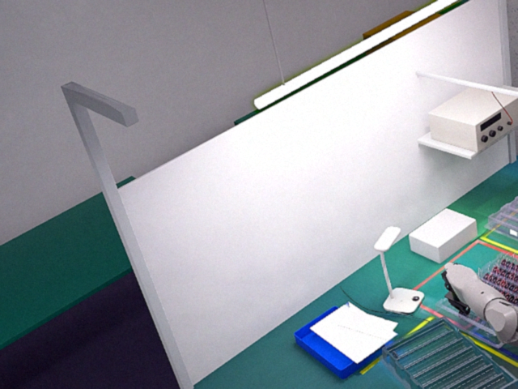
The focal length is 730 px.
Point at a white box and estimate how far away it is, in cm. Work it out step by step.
Pixel: (452, 234)
Edge pixels: (418, 253), (469, 217)
Apparent span = √((469 - 418)² + (253 - 217)²) = 62 px
Physical span ≈ 27.6 cm
Distance from the camera = focal length × physical span / apparent span = 730 × 27.6 / 62 = 325.0 cm
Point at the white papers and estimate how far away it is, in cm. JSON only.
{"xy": [350, 342], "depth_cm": 277.4}
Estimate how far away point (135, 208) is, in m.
2.463
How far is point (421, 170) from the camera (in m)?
3.289
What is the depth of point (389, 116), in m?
3.067
